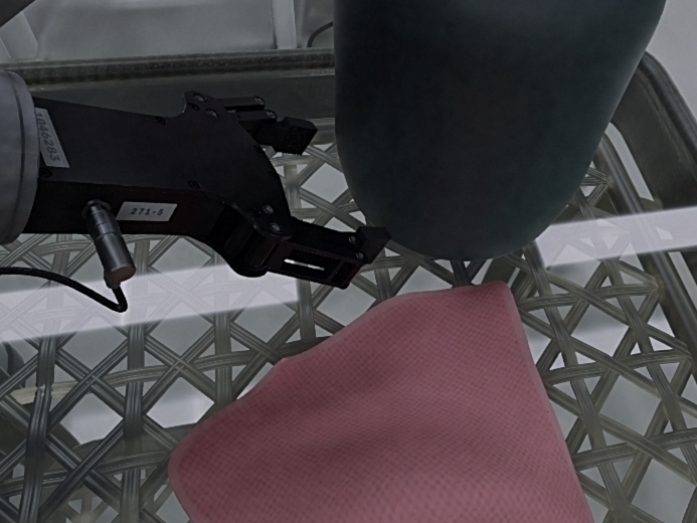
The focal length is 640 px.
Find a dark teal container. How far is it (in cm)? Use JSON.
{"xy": [528, 52], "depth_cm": 22.3}
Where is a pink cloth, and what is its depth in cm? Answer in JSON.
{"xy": [400, 450], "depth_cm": 24.4}
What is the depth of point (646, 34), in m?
0.245
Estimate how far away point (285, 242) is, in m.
0.254
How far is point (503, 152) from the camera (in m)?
0.264
